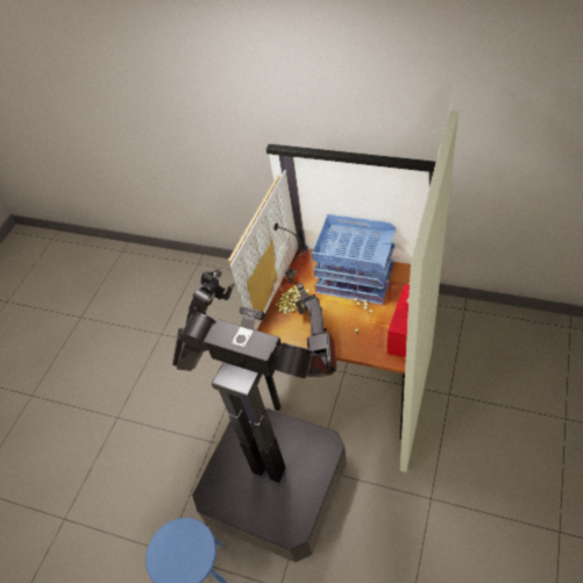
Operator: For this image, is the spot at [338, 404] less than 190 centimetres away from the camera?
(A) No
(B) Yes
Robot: (A)
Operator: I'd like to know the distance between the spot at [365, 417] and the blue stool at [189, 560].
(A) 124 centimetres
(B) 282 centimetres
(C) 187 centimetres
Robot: (A)
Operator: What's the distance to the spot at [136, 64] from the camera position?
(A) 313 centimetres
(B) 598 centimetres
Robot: (A)
